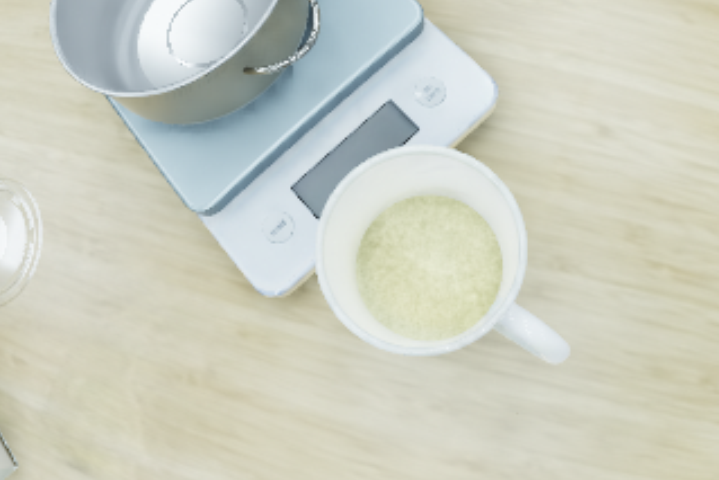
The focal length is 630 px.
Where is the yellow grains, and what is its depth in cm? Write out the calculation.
Location: (433, 296)
Edge pixels: (429, 193), (429, 340)
Size in the image = 340 - 193 = 147 px
True size ≈ 6.2 cm
Distance from the camera = focal length · true size / size in the image = 630 · 6.2 / 147 = 26.6 cm
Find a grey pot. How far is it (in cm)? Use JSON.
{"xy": [147, 30], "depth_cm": 31.2}
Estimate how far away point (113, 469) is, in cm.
29.6
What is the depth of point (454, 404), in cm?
27.9
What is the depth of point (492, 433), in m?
0.273
